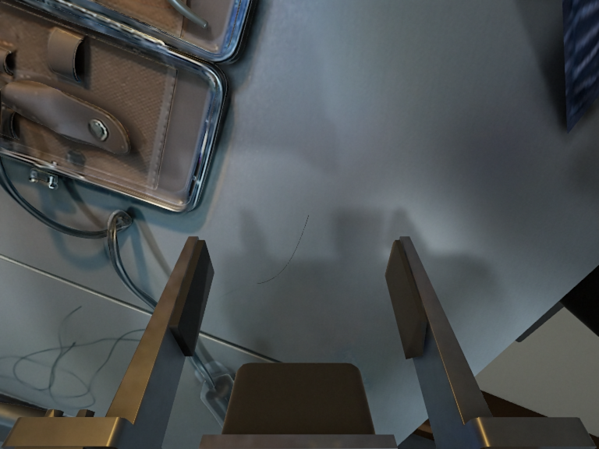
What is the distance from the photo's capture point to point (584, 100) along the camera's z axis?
0.516ft

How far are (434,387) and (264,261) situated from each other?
5.18 inches

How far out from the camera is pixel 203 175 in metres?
0.169

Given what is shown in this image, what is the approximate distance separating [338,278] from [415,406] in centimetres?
15.6

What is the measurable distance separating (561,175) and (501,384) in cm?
156.2

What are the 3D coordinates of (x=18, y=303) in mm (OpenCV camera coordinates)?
(-201, 57, 224)

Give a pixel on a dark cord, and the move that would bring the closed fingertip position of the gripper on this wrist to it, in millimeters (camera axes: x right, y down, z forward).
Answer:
(123, 276), offset (-99, 15, 36)

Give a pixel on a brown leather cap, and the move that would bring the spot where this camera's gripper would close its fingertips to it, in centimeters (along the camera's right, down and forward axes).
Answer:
[113, 139], offset (-9.4, -5.8, 1.8)

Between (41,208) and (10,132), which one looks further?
(41,208)

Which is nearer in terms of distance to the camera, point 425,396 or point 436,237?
point 425,396

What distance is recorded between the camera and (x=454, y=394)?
8.7 cm

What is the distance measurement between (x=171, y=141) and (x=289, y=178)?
0.068 m

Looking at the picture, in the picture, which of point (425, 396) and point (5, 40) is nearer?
point (425, 396)

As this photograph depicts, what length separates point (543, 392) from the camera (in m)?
1.386

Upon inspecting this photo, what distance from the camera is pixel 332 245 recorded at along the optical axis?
205 millimetres

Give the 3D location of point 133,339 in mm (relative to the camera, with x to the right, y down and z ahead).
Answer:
(-127, 88, 240)

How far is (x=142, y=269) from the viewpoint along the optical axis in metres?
0.212

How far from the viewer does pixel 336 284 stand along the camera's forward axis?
218 mm

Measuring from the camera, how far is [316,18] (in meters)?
0.150
